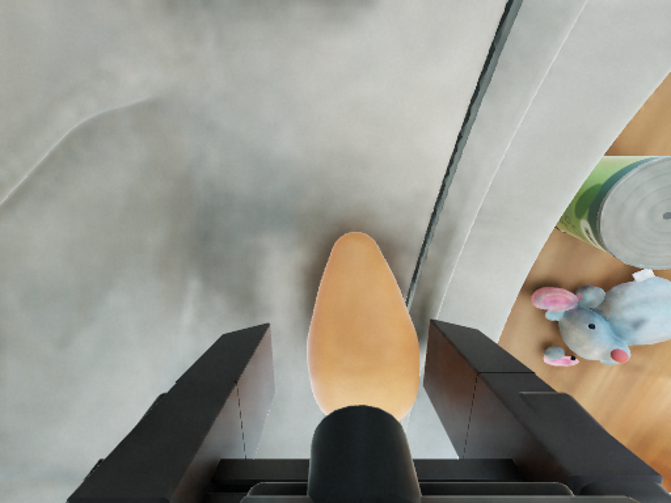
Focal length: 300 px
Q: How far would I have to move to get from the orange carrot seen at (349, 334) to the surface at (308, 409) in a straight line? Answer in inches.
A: Straight line: 2.1 in.
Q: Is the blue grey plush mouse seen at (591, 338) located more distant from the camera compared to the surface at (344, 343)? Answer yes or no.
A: Yes.
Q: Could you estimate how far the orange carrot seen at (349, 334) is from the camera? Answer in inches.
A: The camera is 3.0 in from the orange carrot seen at (349, 334).
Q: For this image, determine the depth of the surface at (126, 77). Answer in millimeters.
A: Estimated at 57 mm.
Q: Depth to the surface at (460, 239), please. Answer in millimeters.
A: I'd say 87 mm.
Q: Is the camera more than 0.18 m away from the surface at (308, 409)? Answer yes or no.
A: No.
